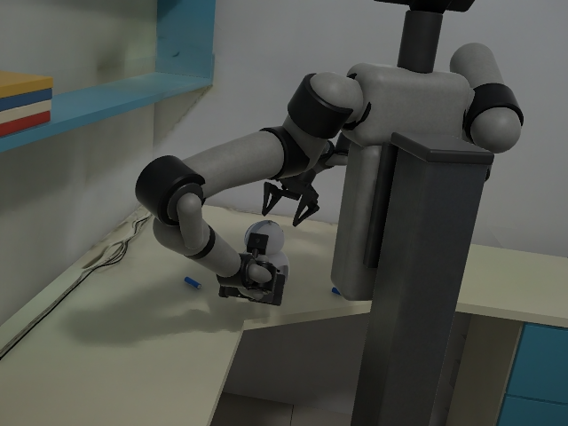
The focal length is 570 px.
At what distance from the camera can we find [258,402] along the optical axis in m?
2.163

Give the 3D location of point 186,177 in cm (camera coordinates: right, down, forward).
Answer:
(-13.6, -5.0, 80.1)

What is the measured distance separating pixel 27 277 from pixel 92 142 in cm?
39.6

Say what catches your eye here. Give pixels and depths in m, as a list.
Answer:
- blue wall shelf (174, 35): 1.807 m
- yellow book (11, 83): 0.840 m

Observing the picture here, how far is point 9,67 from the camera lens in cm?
104.7

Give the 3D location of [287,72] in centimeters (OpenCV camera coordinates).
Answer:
(1.0, -44.1, 179.9)

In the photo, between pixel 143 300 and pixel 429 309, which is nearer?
pixel 429 309

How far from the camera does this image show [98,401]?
0.956m

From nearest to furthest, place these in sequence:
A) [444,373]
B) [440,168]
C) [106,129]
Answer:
[440,168], [106,129], [444,373]

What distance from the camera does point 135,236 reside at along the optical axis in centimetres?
164.3

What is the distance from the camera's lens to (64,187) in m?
1.329

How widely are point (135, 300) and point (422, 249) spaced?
2.320 feet

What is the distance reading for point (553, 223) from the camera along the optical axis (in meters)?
1.832

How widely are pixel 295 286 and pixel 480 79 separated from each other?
2.264 ft

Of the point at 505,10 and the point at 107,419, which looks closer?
the point at 107,419

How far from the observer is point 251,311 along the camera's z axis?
129.9 centimetres

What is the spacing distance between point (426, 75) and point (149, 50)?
3.595ft

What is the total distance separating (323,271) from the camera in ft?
5.102
